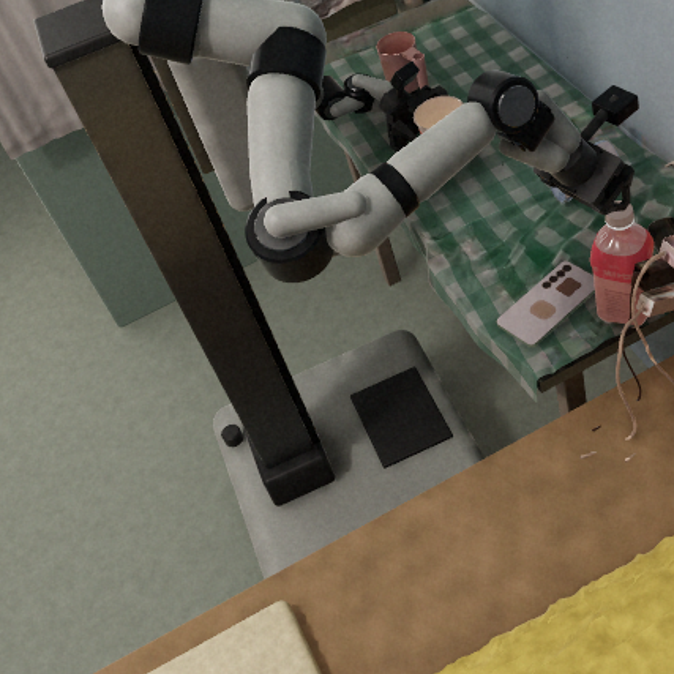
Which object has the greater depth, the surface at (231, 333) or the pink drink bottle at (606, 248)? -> surface at (231, 333)
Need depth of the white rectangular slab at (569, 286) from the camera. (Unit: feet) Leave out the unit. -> 5.2
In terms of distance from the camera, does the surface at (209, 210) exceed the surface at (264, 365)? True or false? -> False.
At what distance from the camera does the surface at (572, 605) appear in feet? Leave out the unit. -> 4.4
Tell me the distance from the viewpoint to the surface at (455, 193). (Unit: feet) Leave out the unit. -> 5.9
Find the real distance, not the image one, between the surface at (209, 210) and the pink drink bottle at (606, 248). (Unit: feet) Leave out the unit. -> 1.9
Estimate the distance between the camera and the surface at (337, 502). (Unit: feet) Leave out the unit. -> 6.6
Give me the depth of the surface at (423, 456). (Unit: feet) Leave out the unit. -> 6.7
